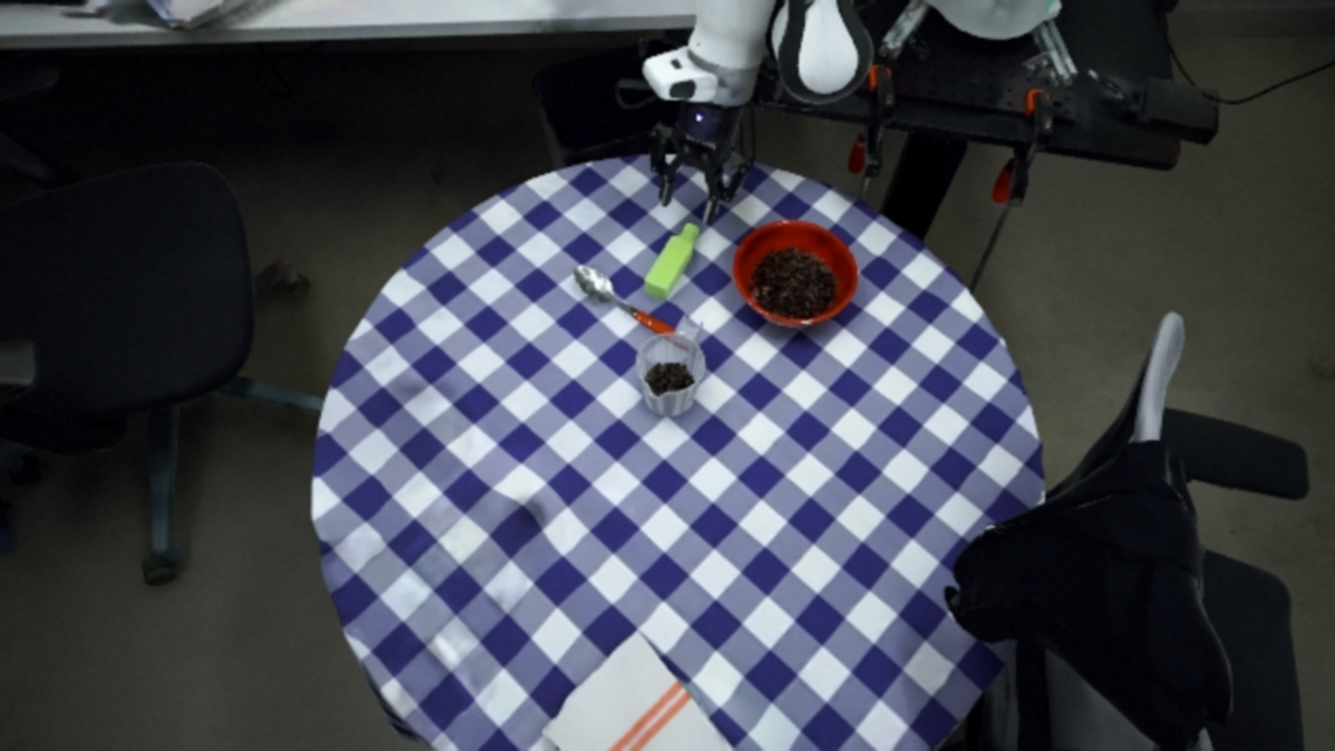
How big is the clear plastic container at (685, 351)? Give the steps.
Actual size ≈ 10.1 cm
Edge pixels: (670, 333), (670, 415)
Size in pixels = 415 - 333 = 82 px
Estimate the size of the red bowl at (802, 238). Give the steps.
Actual size ≈ 16.2 cm
Edge pixels: (734, 274), (857, 274)
Size in pixels = 857 - 734 = 123 px
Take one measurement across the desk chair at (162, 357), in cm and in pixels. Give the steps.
Actual size ≈ 78.1 cm
Edge pixels: (162, 165), (162, 583)
Size in pixels = 583 - 165 = 418 px
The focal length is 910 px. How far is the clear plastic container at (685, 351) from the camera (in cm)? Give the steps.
Distance from the camera = focal length · actual size / size in pixels = 910 · 10.1 / 82 = 112.1 cm
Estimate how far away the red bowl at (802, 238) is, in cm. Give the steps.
Distance from the camera = focal length · actual size / size in pixels = 910 · 16.2 / 123 = 119.9 cm
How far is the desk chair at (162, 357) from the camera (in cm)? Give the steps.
Distance from the camera = focal length · actual size / size in pixels = 910 · 78.1 / 418 = 170.0 cm
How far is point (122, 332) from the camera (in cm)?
147.1
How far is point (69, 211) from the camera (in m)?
1.583
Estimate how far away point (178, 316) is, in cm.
149.0
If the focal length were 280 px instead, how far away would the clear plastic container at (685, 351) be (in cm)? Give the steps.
Distance from the camera = focal length · actual size / size in pixels = 280 · 10.1 / 82 = 34.5 cm
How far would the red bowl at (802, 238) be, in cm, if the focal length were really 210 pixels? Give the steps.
Distance from the camera = focal length · actual size / size in pixels = 210 · 16.2 / 123 = 27.7 cm
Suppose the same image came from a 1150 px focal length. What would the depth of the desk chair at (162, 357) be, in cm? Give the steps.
Distance from the camera = focal length · actual size / size in pixels = 1150 · 78.1 / 418 = 214.9 cm
